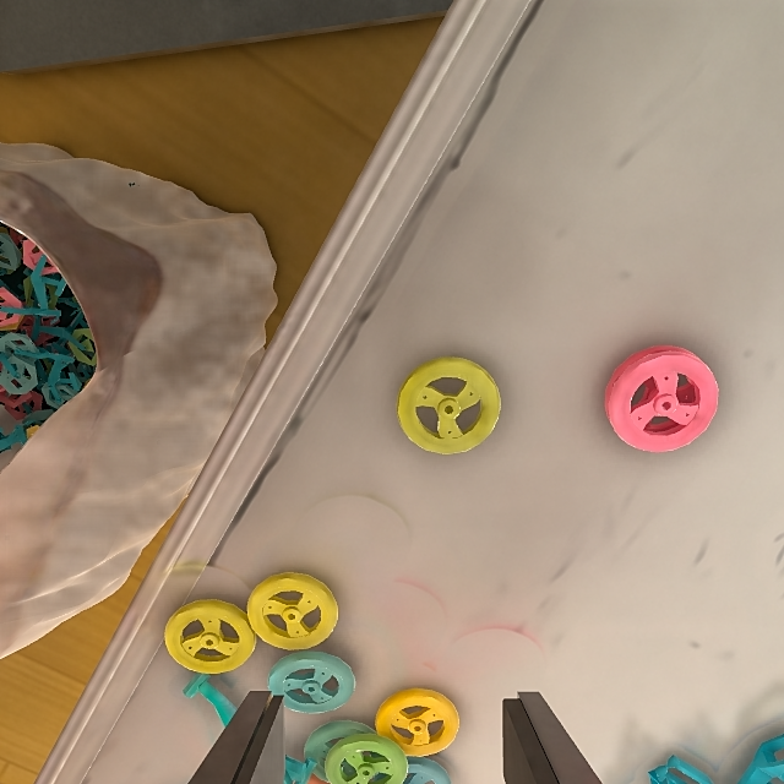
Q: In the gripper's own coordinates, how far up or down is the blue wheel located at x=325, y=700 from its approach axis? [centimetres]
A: The up/down offset of the blue wheel located at x=325, y=700 from the tool axis, in gripper coordinates, is 4.1 cm down.
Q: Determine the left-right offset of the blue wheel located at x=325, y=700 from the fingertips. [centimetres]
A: Probably 2.4 cm to the left.
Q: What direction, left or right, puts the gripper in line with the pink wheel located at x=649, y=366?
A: Right!
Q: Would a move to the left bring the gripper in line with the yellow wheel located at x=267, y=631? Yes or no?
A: Yes.
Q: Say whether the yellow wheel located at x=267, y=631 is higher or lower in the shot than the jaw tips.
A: The yellow wheel located at x=267, y=631 is higher in the shot.
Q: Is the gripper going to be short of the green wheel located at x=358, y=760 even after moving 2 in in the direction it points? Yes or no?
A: Yes.
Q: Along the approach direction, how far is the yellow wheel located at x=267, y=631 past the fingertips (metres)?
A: The yellow wheel located at x=267, y=631: 0.099 m.
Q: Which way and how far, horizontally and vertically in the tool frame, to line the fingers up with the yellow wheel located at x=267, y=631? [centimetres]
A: It's 4.3 cm to the left and 1.4 cm down in the gripper's frame.
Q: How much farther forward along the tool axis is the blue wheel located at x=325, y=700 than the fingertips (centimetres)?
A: 11.0 cm or so.
